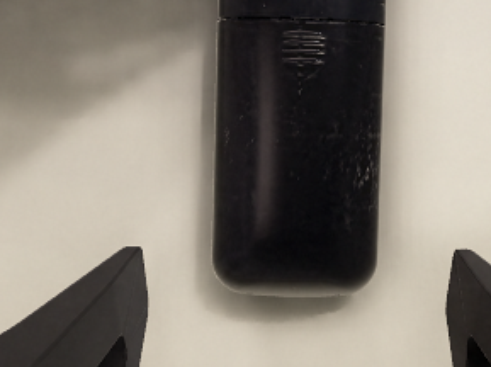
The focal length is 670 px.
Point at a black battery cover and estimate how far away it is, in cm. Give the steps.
Pixel: (267, 214)
Opposite edges: (294, 297), (301, 18)
Size in pixels = sqrt((301 - 294)^2 + (297 - 18)^2) = 279 px
Physical size: about 6.1 cm
Depth = focal length * physical size / size in pixels = 670 * 6.1 / 279 = 14.6 cm
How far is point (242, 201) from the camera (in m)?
0.143
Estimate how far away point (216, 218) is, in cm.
14.7
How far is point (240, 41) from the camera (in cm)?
14.4
